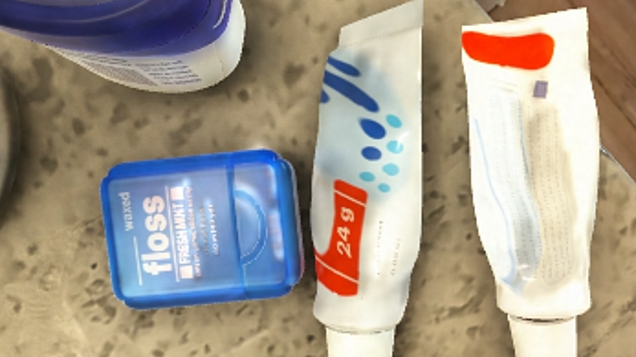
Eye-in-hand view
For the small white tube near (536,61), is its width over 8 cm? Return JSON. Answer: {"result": false}
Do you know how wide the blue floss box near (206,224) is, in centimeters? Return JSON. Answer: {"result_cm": 5.2}
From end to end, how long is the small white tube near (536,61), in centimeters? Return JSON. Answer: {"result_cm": 8.4}
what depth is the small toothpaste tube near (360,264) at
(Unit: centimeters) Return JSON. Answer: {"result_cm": 11.8}
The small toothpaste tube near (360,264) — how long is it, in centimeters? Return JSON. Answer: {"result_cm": 8.2}
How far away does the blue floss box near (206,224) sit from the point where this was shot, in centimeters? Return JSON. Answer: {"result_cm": 12.1}
